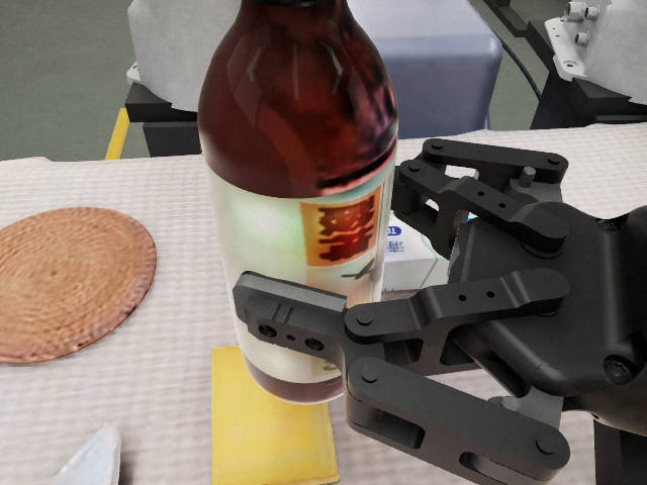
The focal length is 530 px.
How distant is point column 162, row 196 from the brown woven round coaster at column 103, row 282? Use a full sentence.
Measured point to point, the brown woven round coaster at column 103, row 282 and point column 162, row 196 are 110mm apart.
Tell me: the brown woven round coaster at column 103, row 282 or point column 280, row 150, which is nearer the camera? Use a full sentence.
Between the brown woven round coaster at column 103, row 282 and point column 280, row 150, the one that comes first in depth is point column 280, row 150.
Give me the depth of point column 446, row 395. Tell me briefly.
The camera is separated from point column 446, row 395 by 142mm.
What's the camera depth reading for point column 157, row 267? Use a full sentence.
Along the camera's viewing axis, point column 157, row 267 is 420mm out.
How far does point column 184, row 215 lie from the point of view of this shot? Use a full sentence.
The estimated depth of point column 184, row 215 from the camera is 463mm.
Who's farther from the camera here, point column 457, row 330 or point column 162, row 196? Use a full sentence.
Looking at point column 457, row 330 and point column 162, row 196, the one further back is point column 162, row 196.
How far off is point column 158, row 483 from whoever took this picture? Tell me briefly.
Point column 158, row 483 appears at a camera distance of 304mm.
What's the spatial distance between point column 184, row 215 and point column 457, row 330? Use a full sentence.
The real-world distance between point column 184, row 215 and point column 457, row 330 is approximately 339mm.
